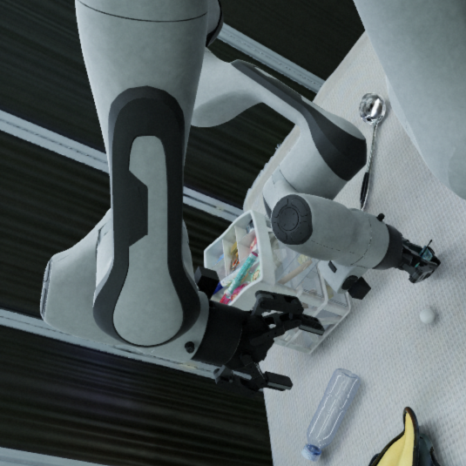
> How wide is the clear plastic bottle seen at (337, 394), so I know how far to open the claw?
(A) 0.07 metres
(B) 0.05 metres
(B)
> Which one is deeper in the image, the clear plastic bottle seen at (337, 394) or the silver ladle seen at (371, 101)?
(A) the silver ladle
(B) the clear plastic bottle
(A)
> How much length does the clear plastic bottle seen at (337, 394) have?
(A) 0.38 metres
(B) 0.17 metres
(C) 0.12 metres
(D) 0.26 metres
(B)
